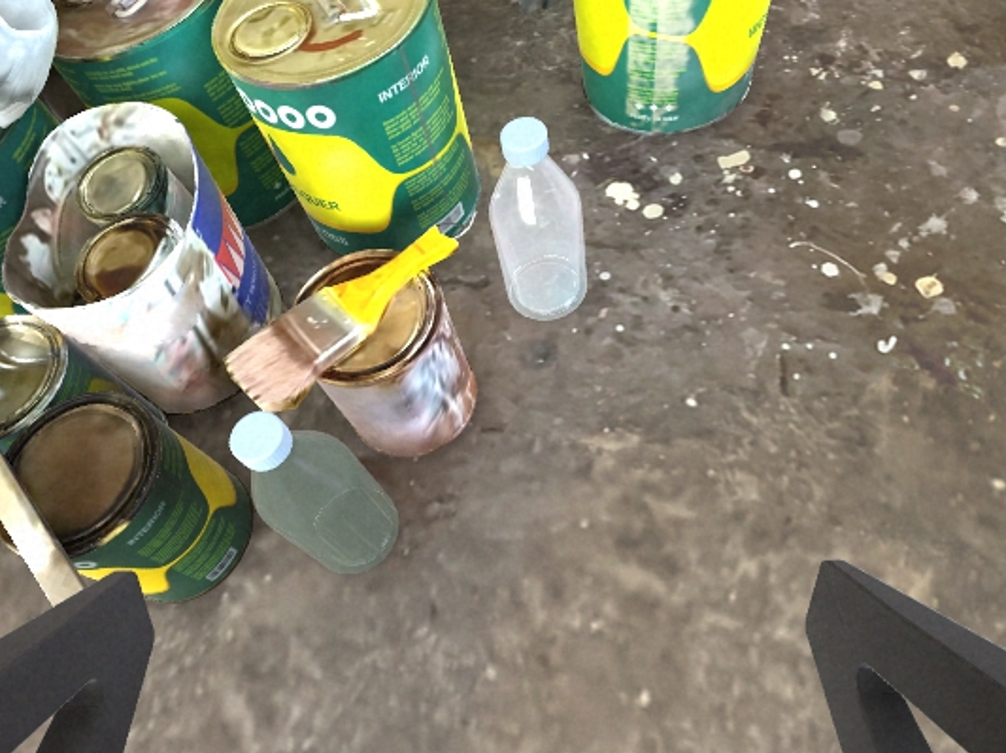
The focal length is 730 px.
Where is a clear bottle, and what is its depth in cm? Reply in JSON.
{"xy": [535, 199], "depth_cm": 50.6}
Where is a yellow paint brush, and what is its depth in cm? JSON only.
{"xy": [357, 314], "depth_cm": 47.4}
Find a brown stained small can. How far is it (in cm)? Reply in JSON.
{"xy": [429, 402], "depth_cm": 51.6}
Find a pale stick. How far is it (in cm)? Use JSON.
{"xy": [36, 550], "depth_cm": 42.9}
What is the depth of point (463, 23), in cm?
82.5
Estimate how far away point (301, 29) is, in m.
0.529
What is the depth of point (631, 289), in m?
0.620
